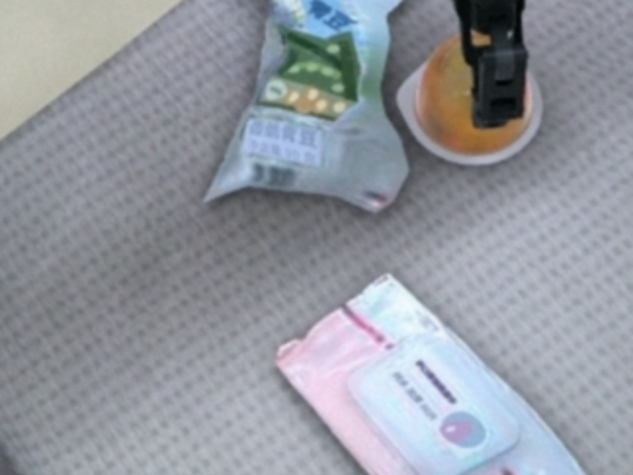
### How far do you reckon the spot at pixel (x=465, y=0) is from the silver snack bag located at (x=317, y=45) in feet? Number only.
0.5

### In this image, is the spot at pixel (x=284, y=42) over 7 ft away from the camera? Return a boolean.
false

### I want to know how far the silver snack bag located at (x=317, y=45) is from the camera. Use feet. Number only.
4.3

